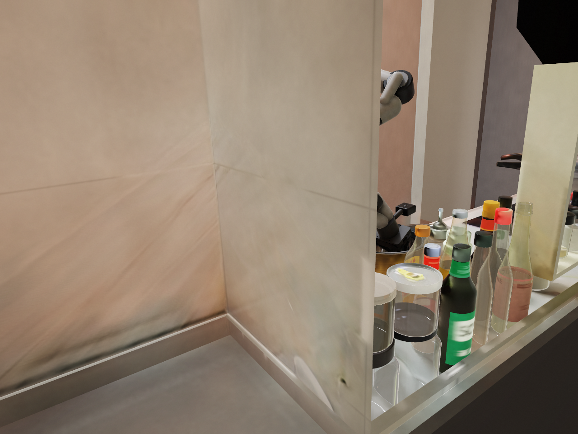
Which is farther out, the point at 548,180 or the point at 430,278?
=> point at 548,180
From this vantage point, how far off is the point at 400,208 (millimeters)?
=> 1105
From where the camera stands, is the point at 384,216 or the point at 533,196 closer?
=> point at 533,196
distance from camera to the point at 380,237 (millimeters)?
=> 1087
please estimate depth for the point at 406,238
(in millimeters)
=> 1072
